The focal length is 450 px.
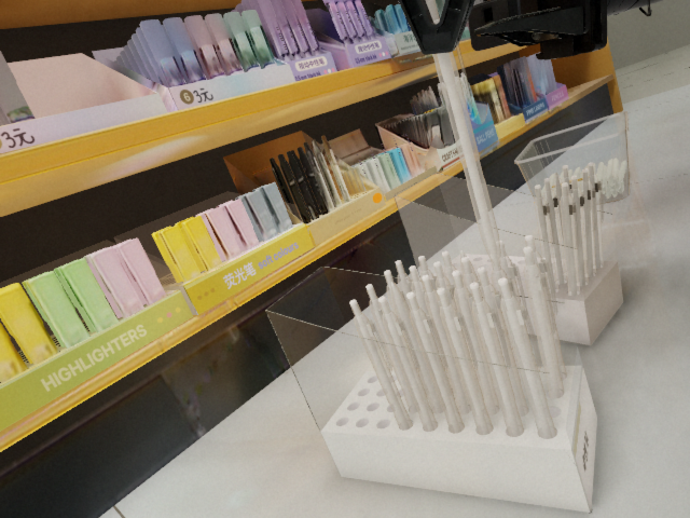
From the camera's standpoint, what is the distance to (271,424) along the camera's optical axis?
44.7cm

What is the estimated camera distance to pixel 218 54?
556 mm

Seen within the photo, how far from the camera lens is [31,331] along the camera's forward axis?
0.373m

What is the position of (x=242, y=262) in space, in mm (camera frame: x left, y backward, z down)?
(114, -497, 4)

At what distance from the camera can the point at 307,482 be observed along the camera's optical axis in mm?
347

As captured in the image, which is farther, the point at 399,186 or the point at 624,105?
the point at 624,105

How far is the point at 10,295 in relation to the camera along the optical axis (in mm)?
365

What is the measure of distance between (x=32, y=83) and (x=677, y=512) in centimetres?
68.6

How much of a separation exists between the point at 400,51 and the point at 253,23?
0.827 feet

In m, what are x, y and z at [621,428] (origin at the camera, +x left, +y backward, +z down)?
(-0.176, -0.285, 0.108)

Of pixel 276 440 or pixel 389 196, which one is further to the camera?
pixel 389 196

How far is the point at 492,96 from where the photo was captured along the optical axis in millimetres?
956

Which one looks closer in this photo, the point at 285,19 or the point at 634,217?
the point at 634,217

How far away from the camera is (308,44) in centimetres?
65.8

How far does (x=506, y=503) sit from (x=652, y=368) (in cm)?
15.4

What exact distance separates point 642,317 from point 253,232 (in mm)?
395

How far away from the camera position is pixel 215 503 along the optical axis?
1.199 ft
